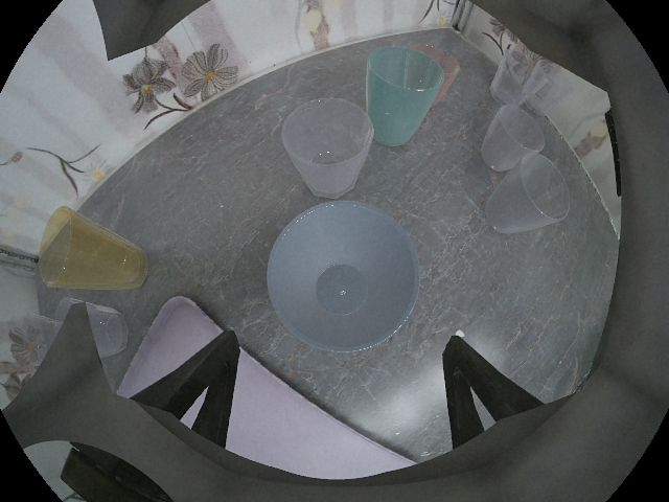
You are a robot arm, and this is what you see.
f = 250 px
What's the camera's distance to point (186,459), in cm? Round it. roughly 1 centimeter
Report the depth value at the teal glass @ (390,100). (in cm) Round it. roughly 22 centimeters
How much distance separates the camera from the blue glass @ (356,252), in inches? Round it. roughly 9 inches
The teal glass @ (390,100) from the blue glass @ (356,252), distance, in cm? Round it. roughly 15 centimeters
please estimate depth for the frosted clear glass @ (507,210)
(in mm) roughly 230 millimeters
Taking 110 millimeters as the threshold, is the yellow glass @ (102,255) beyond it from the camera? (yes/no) yes
